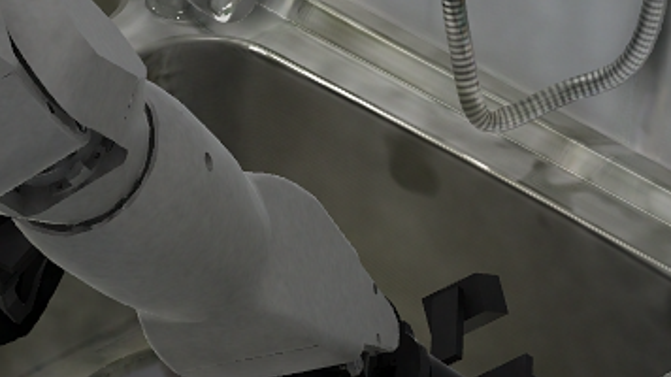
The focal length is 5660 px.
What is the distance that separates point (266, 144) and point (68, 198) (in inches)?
27.09

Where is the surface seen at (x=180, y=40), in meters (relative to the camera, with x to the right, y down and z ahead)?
(-0.097, -0.092, 3.522)

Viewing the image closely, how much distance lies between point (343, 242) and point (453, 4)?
0.849ft

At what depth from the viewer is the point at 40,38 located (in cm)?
275.5

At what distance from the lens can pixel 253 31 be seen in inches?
139.04

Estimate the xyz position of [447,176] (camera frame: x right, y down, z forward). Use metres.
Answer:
(0.068, -0.007, 3.435)

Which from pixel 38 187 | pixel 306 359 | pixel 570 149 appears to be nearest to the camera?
pixel 38 187

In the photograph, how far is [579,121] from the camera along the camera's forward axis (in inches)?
135.09

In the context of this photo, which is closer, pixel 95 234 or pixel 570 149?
pixel 95 234

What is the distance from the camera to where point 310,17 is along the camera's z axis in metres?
3.533

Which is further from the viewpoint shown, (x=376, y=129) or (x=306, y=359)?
(x=376, y=129)

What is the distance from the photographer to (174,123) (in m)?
2.906

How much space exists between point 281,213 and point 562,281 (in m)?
0.388

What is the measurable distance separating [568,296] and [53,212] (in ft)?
1.975

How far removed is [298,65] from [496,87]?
129 mm

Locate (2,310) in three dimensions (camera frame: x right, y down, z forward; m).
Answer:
(-0.195, 0.071, 3.313)

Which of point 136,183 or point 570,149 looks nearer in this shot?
point 136,183

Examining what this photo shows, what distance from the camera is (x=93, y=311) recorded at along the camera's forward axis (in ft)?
11.676

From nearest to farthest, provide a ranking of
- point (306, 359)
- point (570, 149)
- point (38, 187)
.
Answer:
point (38, 187)
point (306, 359)
point (570, 149)

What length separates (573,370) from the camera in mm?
3408

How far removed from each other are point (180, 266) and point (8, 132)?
0.210 m

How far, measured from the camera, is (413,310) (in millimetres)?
3490

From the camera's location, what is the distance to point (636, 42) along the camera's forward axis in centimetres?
335.1
